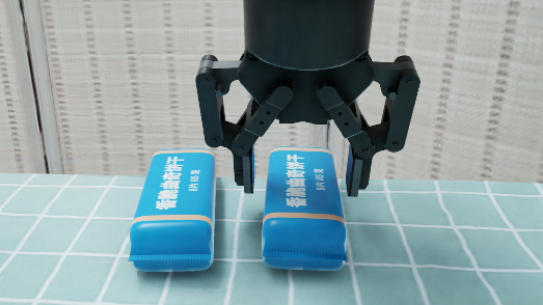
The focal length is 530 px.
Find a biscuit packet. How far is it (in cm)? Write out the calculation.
Location: (292, 198)
Edges: (263, 208), (342, 208)
Span in pixels = 342 - 263 = 79 px
Actual span ≈ 5.1 cm
Distance = focal length * actual span / span in pixels = 530 * 5.1 / 79 = 34.2 cm
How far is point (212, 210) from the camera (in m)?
0.36
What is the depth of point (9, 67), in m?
0.88
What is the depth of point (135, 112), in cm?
88.7
